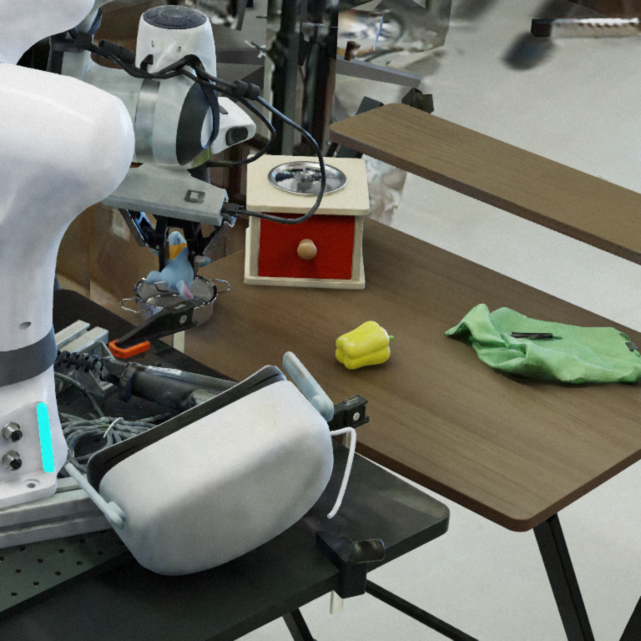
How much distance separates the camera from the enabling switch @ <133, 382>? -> about 2.18 m
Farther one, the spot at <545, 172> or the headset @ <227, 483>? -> the spot at <545, 172>
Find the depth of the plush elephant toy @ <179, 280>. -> about 2.53 m
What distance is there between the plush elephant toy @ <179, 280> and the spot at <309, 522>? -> about 0.54 m
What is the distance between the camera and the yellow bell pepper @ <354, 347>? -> about 2.49 m
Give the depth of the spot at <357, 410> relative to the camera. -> about 2.20 m
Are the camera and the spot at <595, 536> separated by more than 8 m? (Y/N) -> N
